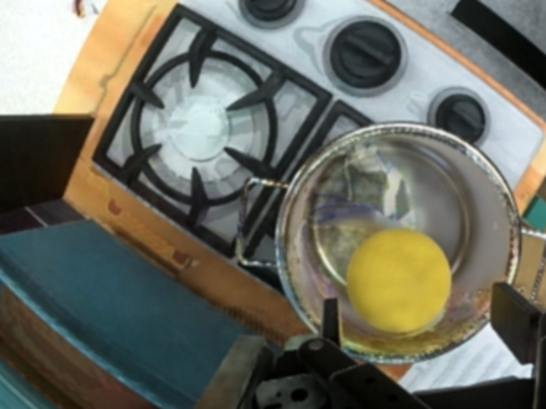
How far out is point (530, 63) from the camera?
26.93 inches

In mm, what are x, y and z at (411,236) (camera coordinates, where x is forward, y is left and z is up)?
(199, -74, -18)

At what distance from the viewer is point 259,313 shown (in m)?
0.305

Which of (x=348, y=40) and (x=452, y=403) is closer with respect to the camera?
(x=452, y=403)

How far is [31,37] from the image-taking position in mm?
920

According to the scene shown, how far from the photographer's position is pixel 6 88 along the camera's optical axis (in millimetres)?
958

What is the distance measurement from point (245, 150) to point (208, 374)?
0.150m

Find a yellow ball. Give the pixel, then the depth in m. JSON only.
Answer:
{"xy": [388, 296], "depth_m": 0.186}

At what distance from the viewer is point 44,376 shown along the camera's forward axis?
0.203m

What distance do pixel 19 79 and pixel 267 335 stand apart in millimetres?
1095

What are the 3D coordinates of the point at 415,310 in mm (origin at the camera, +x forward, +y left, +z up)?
(184, -72, -56)

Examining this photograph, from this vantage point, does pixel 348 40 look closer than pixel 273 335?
Yes

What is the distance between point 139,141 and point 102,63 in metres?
0.085

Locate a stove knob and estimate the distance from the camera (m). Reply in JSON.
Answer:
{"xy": [361, 57], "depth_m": 0.235}

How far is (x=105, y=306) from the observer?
191 mm

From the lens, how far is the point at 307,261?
0.241 m

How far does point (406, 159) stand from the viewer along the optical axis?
0.766 ft

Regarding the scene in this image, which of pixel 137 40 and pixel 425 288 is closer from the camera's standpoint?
pixel 425 288

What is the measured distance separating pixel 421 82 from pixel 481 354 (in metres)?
0.234
